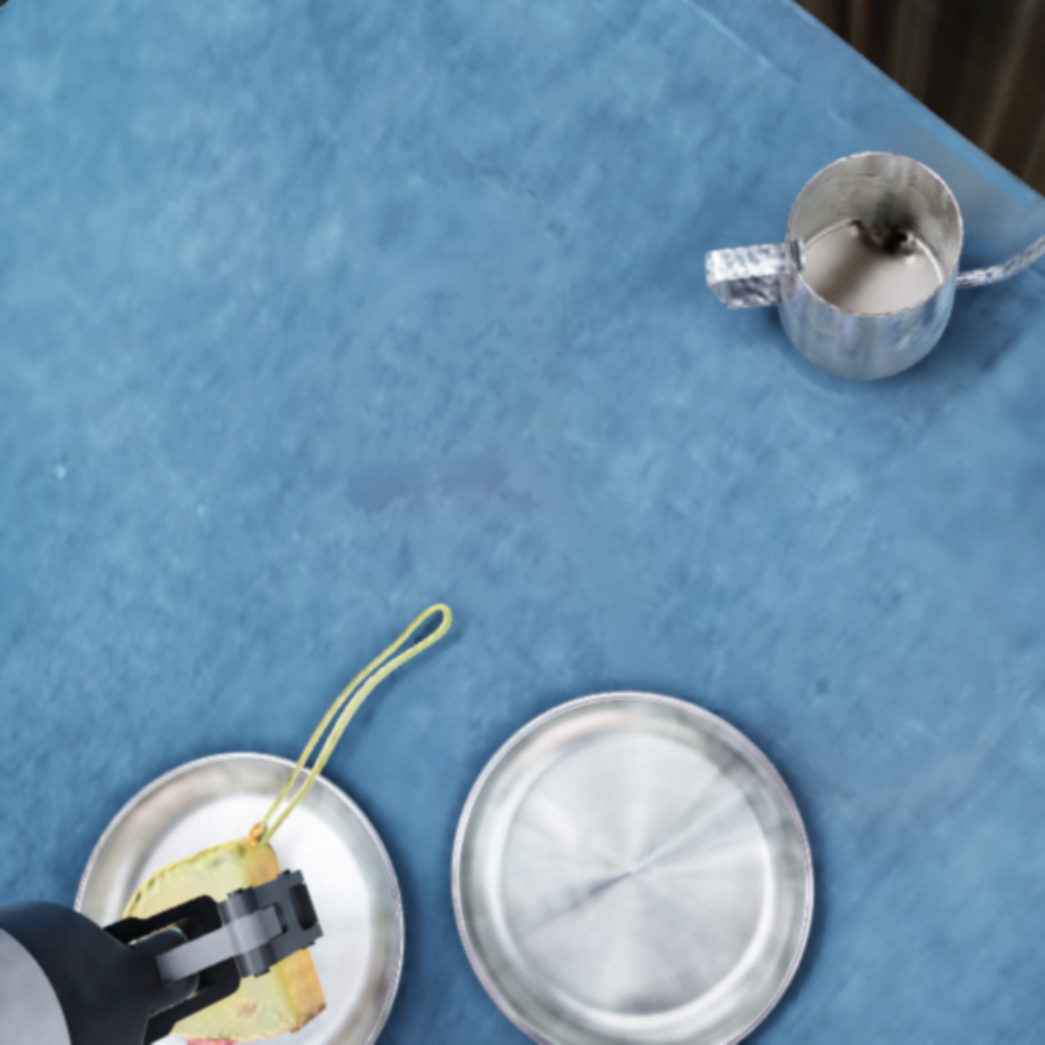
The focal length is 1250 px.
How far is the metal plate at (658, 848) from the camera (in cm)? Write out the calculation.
Actual size: about 13.9 cm
Edges: (450, 867), (812, 867)
Size in pixels = 812 - 450 = 362 px
Depth = focal length * actual size / size in pixels = 1250 * 13.9 / 362 = 48.0 cm
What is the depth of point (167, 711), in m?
0.53
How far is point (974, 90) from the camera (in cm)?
67.3
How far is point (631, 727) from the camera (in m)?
0.49
